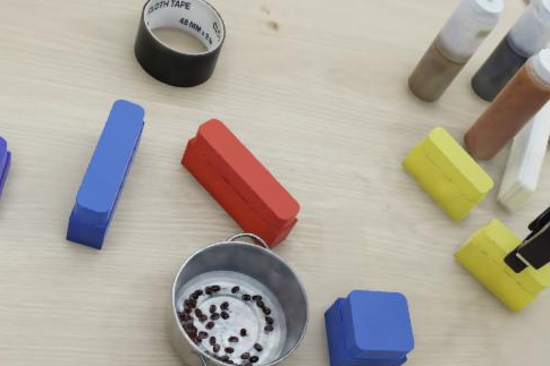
Could you estimate how far the long blue toy brick seen at 91,214 is from the camera?

roughly 0.615 meters

How wide is the metal pot seen at 246,273, so I know how far to open the claw?

roughly 0.124 meters

Checking: how far is the black tape roll seen at 186,74 from my camera right now?

roughly 0.762 meters

What is the true 3D distance from the metal pot seen at 246,273 to the black tape roll seen at 186,74?

roughly 0.229 meters

What depth does the camera see the metal pot seen at 246,273 at?

roughly 0.694 meters

camera to the red toy brick seen at 228,159 distance pls

roughly 0.688 meters

